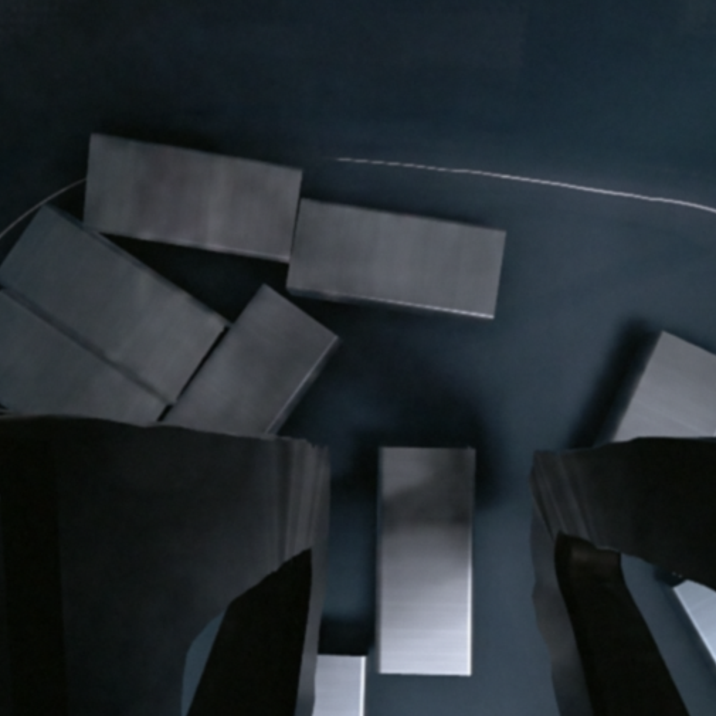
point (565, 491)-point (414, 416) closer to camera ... point (565, 491)
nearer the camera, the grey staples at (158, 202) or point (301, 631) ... point (301, 631)
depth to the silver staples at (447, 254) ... 97 millimetres
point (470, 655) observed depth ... 94 millimetres
